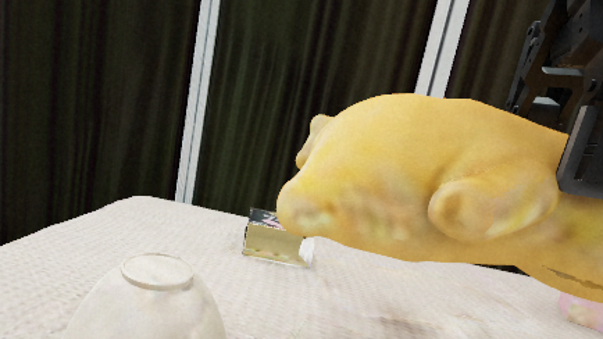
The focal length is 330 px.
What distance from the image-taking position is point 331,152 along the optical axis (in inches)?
7.85

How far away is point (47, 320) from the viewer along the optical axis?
0.191m

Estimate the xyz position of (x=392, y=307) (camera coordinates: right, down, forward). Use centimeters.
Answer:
(8.5, 14.7, 37.3)

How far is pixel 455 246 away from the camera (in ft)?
0.619

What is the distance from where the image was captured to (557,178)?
0.602ft

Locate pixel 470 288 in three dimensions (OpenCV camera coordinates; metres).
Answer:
(0.207, 0.161, 0.501)

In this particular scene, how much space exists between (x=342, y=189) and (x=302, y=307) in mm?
179

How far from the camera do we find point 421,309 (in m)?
0.389

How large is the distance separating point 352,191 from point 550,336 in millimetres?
348

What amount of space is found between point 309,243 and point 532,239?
250 mm

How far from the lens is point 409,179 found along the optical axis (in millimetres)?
180

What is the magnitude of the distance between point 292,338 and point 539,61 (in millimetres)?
240

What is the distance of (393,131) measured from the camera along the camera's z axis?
0.187 meters

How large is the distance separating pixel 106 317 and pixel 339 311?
0.230 m

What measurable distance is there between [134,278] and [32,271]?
0.165 metres

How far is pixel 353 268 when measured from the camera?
466 millimetres

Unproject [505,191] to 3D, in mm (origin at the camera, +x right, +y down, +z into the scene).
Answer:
(80, 11, 169)

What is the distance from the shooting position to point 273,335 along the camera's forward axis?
0.846 ft
